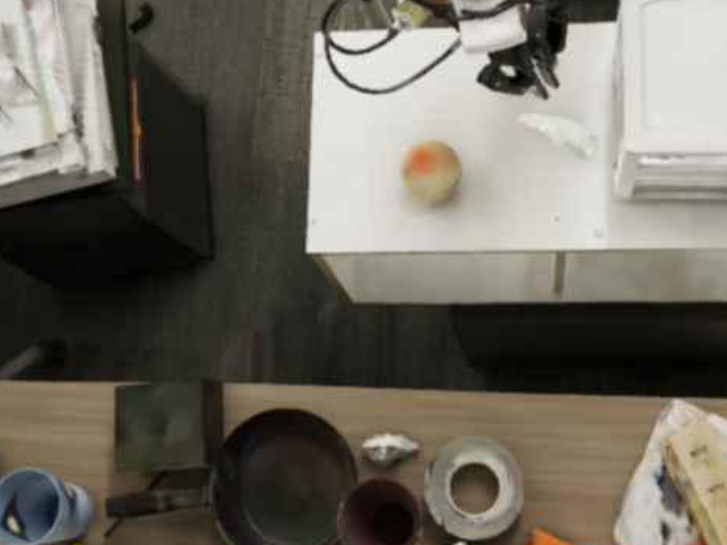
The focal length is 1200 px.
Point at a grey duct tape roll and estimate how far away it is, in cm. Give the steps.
Position in the image: (497, 513)
Endpoints: (473, 436), (473, 540)
Size in pixels = 540 - 436 = 104 px
Physical size: about 11.4 cm
Distance from the camera = focal length * physical size / size in pixels = 1200 * 11.4 / 104 = 131.5 cm
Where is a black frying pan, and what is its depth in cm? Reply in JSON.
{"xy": [288, 463], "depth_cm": 145.1}
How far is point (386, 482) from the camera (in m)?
1.313
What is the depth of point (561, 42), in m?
1.349
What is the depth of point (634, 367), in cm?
212.4
